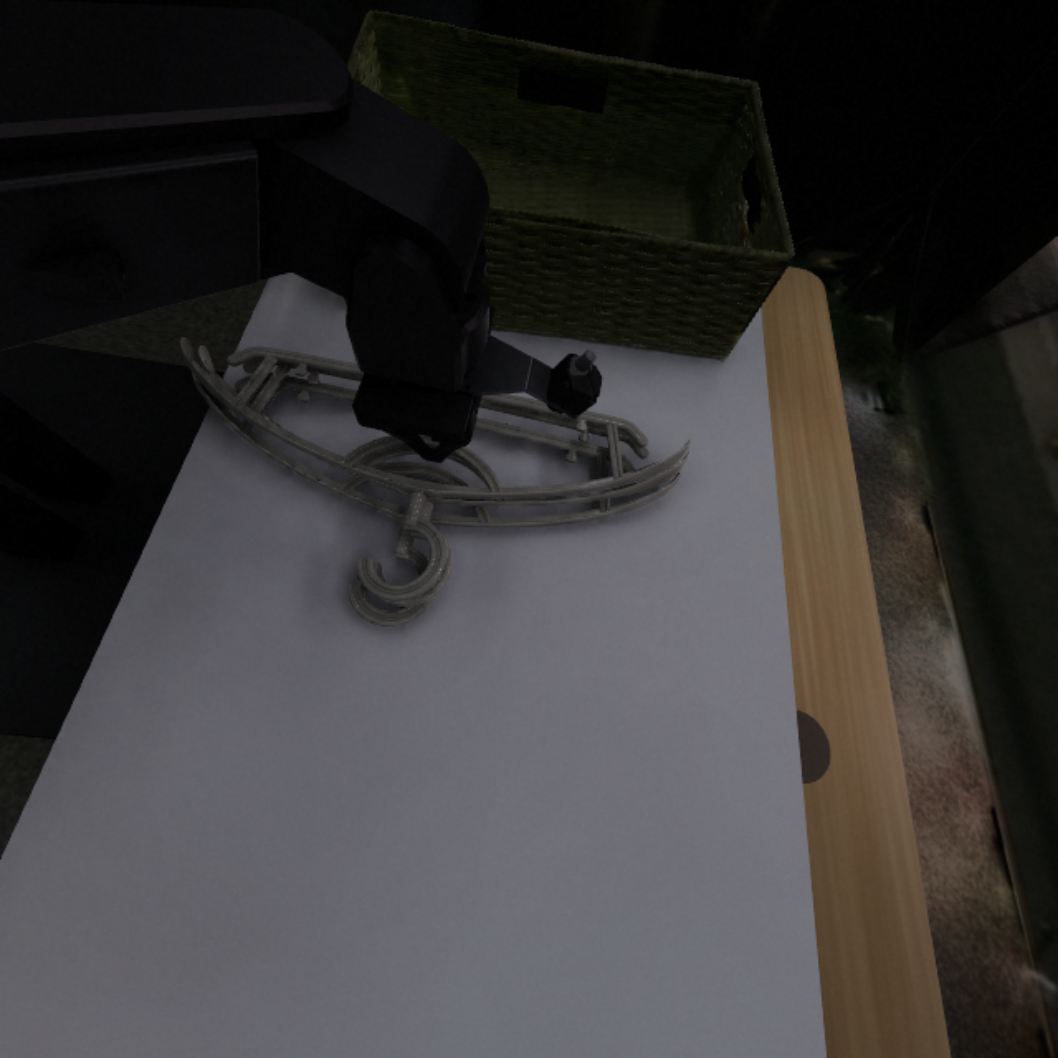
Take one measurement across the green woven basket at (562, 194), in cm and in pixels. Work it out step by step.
Physical size ≈ 28.8 cm
Edge pixels: (537, 335), (590, 54)
Size in the image = sqrt((590 - 537)^2 + (335 - 54)^2) = 286 px
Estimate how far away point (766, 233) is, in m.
0.45
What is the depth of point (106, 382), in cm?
84.5
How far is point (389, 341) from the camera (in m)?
0.24
